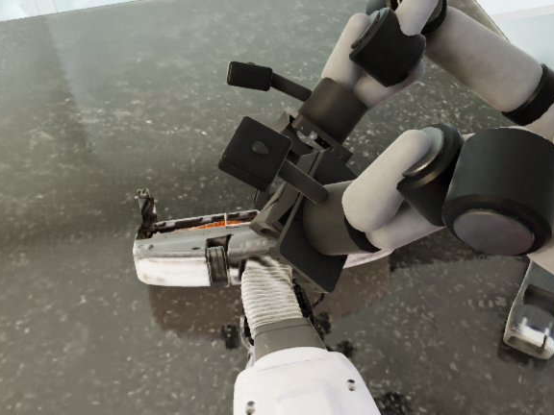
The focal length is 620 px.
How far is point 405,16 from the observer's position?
0.555m

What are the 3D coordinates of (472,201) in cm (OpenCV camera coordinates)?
(11.2, -0.4, 35.5)

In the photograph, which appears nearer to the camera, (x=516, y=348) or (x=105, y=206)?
(x=516, y=348)

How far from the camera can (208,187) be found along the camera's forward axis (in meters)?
0.737

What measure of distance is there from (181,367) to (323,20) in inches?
23.81

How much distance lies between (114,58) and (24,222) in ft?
1.056

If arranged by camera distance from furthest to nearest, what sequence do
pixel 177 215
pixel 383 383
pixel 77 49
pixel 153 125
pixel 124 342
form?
1. pixel 77 49
2. pixel 153 125
3. pixel 177 215
4. pixel 124 342
5. pixel 383 383

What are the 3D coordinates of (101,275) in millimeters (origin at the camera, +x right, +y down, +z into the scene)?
(-188, 73, 659)

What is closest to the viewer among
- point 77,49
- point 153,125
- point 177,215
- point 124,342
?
point 124,342

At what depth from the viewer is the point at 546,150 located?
36.3 centimetres

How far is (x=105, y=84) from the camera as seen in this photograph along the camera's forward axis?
2.886ft

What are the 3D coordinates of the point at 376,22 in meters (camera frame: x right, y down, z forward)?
(0.089, -0.166, 0.555)

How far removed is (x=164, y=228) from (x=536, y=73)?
0.411 metres

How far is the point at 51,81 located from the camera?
89.0 centimetres

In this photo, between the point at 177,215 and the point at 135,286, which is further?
the point at 177,215

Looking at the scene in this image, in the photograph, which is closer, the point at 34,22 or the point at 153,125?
the point at 153,125

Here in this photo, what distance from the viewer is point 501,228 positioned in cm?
35.9

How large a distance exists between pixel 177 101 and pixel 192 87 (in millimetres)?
34

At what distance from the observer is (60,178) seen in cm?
75.8

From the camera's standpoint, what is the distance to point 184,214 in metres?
0.711

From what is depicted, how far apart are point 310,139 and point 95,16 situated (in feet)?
1.499

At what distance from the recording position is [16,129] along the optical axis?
0.823 metres

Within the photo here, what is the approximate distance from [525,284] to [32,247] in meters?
0.524
